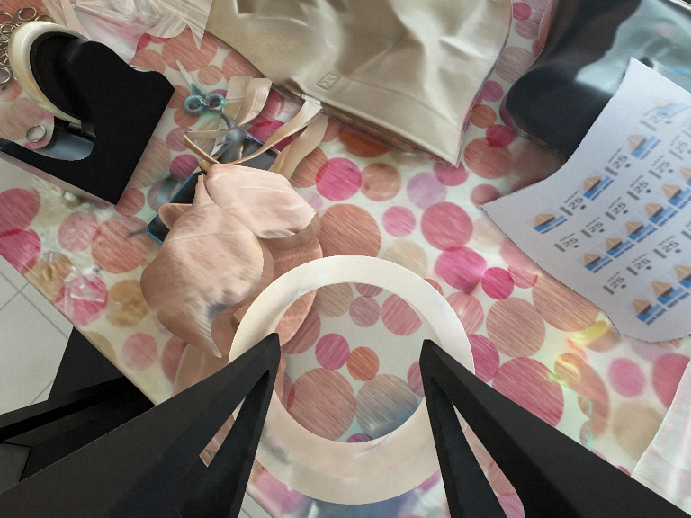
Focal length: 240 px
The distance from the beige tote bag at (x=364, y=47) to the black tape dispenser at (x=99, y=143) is 12.9 inches.
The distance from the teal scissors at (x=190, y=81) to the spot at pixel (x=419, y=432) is 17.4 inches.
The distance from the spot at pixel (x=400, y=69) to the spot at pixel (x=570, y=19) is 9.2 inches.
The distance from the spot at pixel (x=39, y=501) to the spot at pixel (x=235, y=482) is 2.1 inches.
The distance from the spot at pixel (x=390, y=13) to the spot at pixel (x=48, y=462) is 33.0 inches.
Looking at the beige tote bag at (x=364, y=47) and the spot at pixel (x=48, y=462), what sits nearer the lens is the beige tote bag at (x=364, y=47).
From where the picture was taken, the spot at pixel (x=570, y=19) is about 11.9 inches away.
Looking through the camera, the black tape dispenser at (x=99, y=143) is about 10.0 inches away.
